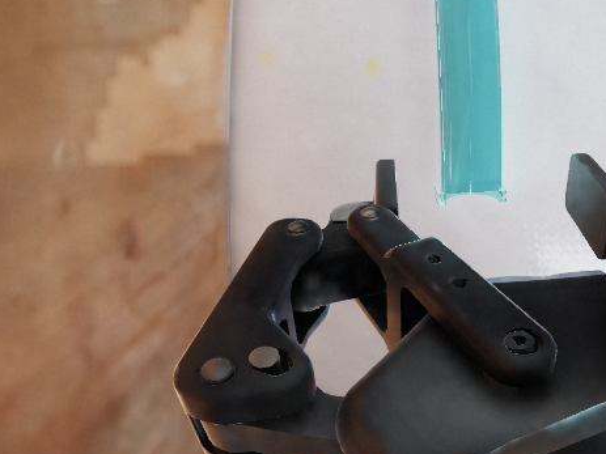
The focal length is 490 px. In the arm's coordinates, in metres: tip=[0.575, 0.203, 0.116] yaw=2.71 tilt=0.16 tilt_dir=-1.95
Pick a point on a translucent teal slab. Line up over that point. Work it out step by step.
Translucent teal slab: at (471, 39)
Where the gripper would land: (444, 121)
Error right in the image ≈ 0.019 m
Error up in the image ≈ 0.050 m
Image right, in the arm's axes = (cos(yaw), sin(yaw)) = (cos(2.71), sin(2.71)) = (-0.908, 0.418)
Image up, in the arm's axes = (-sin(yaw), cos(yaw)) = (-0.418, -0.908)
Move = error right × image right + error up × image up = 0.019 × (-0.908, 0.418) + 0.050 × (-0.418, -0.908) = (-0.038, -0.037) m
Target = tip + move = (0.575, 0.203) + (-0.038, -0.037) = (0.537, 0.166) m
Distance to move = √((-0.038)² + (-0.037)²) = 0.053 m
Lined up before moving (within 0.02 m)? 0.053 ≥ 0.02, so no
